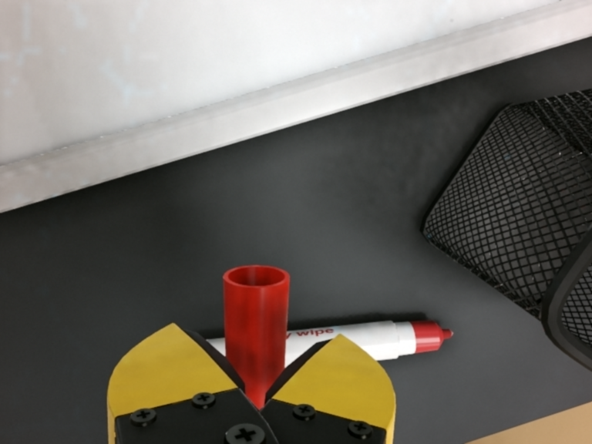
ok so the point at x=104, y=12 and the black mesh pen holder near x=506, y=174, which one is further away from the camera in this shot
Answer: The black mesh pen holder near x=506, y=174.
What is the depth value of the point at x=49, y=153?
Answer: 18.5 centimeters.
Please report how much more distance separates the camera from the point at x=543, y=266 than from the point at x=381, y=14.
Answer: 3.2 centimeters.
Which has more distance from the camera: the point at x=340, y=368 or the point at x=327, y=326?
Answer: The point at x=327, y=326.
